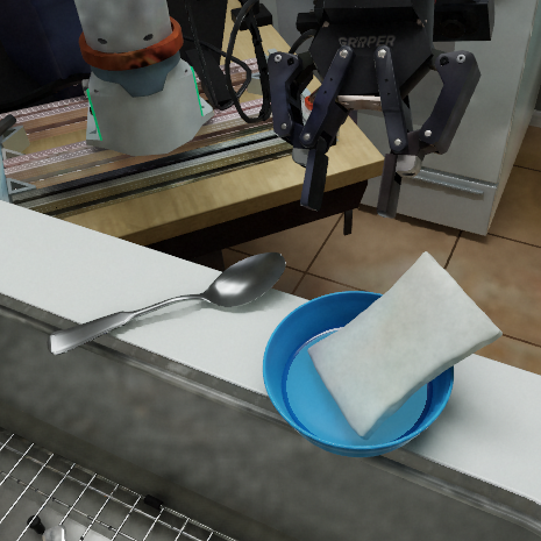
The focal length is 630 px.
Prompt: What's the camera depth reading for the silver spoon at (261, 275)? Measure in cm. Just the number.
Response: 48.6

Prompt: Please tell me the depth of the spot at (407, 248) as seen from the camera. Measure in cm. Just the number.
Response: 179.8

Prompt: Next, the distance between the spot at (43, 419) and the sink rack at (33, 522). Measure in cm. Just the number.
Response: 10.0

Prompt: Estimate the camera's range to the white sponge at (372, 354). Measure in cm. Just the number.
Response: 38.9

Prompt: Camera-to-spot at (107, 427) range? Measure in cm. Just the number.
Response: 58.5

